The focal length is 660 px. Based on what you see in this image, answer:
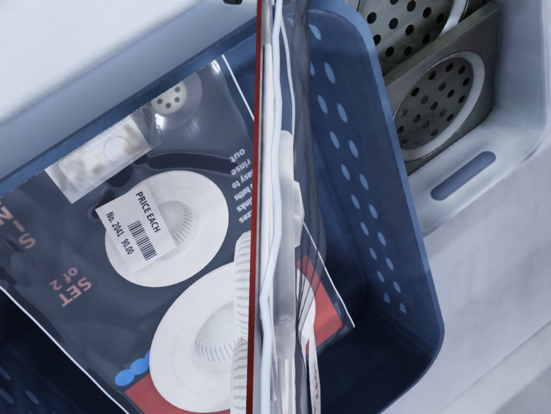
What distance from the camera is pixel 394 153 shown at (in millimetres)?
335

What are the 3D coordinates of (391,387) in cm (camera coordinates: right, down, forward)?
(8.2, 12.7, 46.7)

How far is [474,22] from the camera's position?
14.82 inches

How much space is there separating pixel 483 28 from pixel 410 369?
0.236 metres

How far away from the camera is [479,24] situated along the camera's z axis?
37.8cm

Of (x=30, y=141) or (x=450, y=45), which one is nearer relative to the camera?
(x=30, y=141)

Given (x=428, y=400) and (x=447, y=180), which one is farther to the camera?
(x=428, y=400)

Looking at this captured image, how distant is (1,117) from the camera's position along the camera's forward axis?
0.293 m

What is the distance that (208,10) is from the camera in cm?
29.7

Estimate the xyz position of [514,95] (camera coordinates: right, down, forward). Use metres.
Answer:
(0.155, -0.072, 0.430)

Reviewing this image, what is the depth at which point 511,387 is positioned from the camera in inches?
26.27

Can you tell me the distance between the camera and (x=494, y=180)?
1.400 ft

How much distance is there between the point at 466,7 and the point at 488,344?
383 mm

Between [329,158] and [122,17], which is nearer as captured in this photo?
[122,17]

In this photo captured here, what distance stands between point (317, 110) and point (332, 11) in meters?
0.097

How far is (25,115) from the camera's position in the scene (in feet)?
0.944

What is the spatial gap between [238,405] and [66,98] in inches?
5.79
